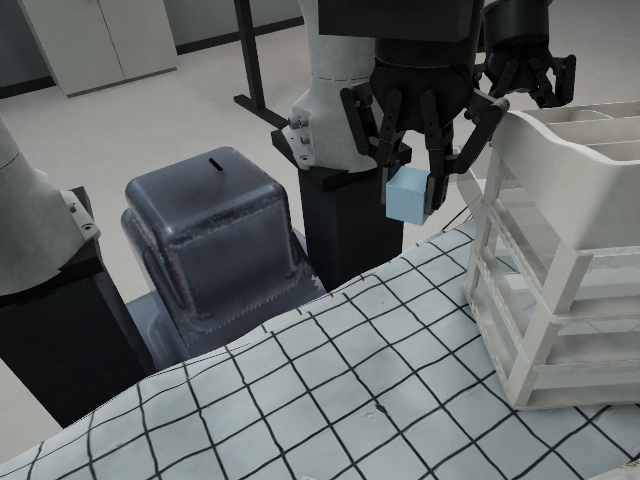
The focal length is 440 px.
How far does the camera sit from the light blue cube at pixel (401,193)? 37.8 centimeters
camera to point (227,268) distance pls 66.0 centimeters
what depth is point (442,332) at 45.7 centimeters
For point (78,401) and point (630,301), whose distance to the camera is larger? Point (78,401)
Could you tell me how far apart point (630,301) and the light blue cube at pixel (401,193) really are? 18.5 centimeters
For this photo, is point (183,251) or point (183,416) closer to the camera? Point (183,416)
